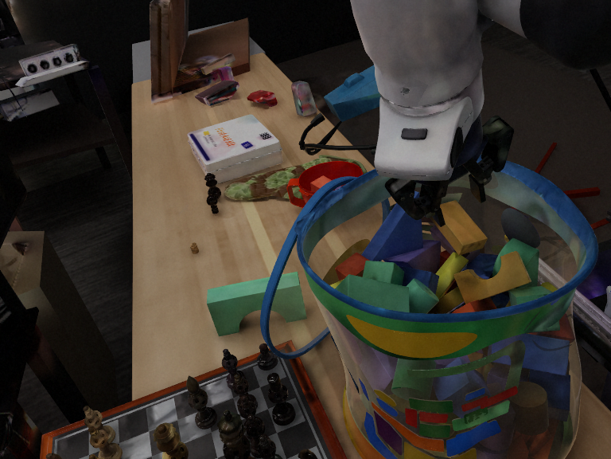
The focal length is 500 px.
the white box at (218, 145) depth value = 1.33 m.
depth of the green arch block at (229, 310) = 0.81 m.
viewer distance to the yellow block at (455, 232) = 0.64 m.
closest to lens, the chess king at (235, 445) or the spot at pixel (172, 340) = The chess king at (235, 445).
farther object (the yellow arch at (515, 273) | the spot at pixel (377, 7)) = The yellow arch at (515, 273).
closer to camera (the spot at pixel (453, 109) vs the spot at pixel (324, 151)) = The spot at pixel (453, 109).
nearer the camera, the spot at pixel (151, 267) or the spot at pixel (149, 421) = The spot at pixel (149, 421).
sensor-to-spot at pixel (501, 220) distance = 0.63 m.
